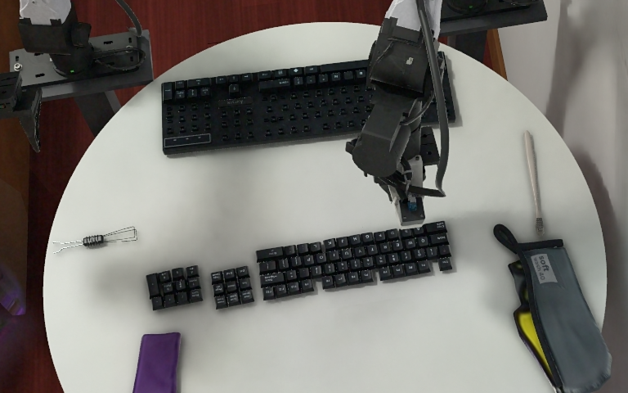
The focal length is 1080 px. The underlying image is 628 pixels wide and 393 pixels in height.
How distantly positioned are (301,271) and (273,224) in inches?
3.50

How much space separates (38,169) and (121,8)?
0.462m

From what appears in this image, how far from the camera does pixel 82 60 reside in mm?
1662

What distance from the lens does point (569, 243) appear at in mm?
1527

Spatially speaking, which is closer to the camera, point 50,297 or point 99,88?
point 50,297

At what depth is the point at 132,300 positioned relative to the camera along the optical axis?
5.038 ft

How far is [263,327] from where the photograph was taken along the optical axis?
1.505m

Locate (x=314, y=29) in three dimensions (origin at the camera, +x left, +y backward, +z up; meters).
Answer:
(-0.001, -1.708, 0.263)

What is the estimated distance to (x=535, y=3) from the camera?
1.659 metres

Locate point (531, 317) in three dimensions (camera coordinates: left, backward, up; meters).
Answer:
(-0.295, -1.468, -0.163)

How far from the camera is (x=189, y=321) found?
1.516m

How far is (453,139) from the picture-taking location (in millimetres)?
1609

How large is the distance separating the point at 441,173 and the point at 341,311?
331mm

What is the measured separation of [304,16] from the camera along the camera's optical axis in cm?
261.4

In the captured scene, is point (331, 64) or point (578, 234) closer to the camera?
point (578, 234)

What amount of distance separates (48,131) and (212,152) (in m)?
1.017

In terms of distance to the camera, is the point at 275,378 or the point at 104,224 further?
the point at 104,224
